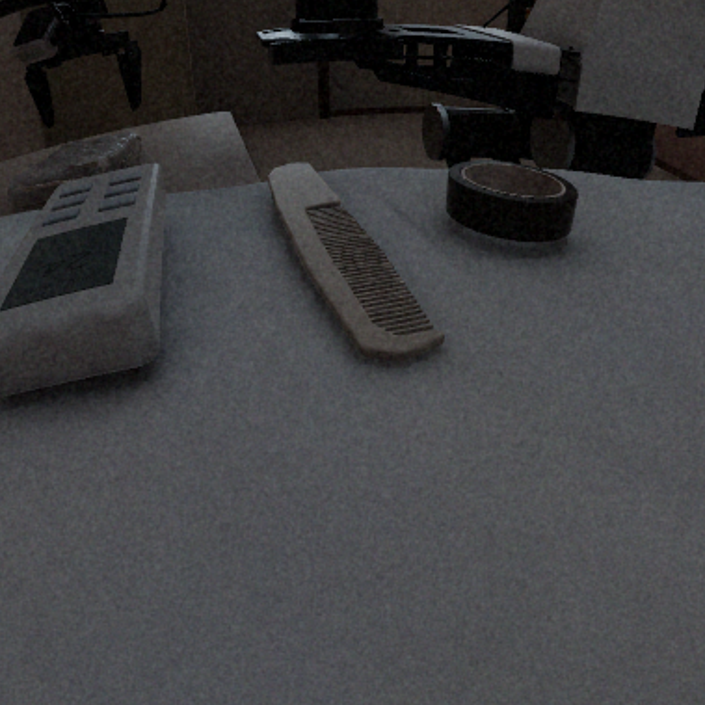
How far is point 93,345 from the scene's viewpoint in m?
0.116

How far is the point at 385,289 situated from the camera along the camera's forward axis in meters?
0.150

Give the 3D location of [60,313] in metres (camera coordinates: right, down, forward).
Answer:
(-0.070, -0.011, 0.113)

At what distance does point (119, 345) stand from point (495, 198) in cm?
13.4

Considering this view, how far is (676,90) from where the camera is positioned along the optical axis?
0.476m

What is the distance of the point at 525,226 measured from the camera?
0.592 feet

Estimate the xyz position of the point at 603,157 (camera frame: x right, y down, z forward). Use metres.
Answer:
(0.300, -0.239, 0.550)

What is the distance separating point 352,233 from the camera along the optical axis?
7.17 inches

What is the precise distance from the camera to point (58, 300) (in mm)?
118

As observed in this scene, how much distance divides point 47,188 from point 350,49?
0.305m

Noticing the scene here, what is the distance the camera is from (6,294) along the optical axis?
0.403 feet

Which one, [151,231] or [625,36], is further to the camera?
[625,36]

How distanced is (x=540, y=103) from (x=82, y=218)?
501mm

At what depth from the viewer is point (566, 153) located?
1.798ft

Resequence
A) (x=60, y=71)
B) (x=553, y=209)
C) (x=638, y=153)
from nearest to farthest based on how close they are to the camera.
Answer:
(x=553, y=209), (x=638, y=153), (x=60, y=71)

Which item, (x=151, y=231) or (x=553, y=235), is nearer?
(x=151, y=231)

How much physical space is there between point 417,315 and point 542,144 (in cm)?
56.4
